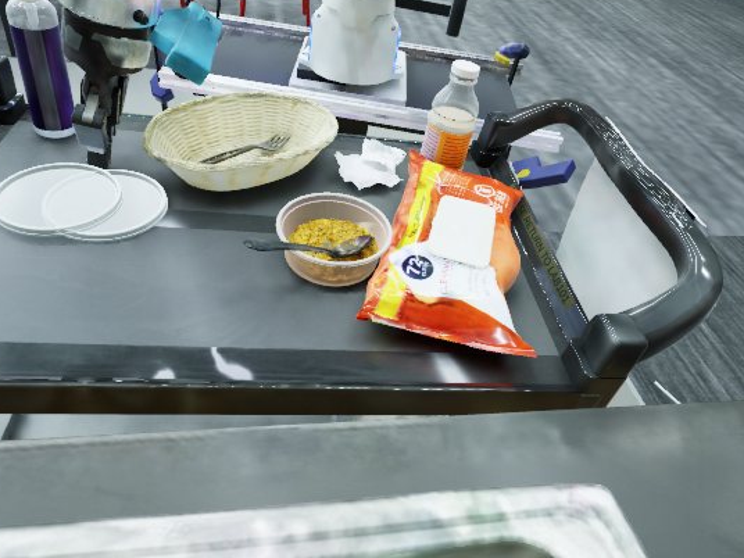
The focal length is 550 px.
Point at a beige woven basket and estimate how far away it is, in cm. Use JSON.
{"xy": [242, 125], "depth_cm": 71.9}
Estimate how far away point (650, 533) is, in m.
0.368
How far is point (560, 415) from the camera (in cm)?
42.9
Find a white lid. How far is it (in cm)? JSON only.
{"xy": [150, 201], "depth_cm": 59.8}
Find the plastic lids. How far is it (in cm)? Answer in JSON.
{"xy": [65, 213], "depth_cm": 55.2}
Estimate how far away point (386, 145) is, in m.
0.782
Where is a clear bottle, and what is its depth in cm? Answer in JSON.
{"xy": [444, 129], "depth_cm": 68.8}
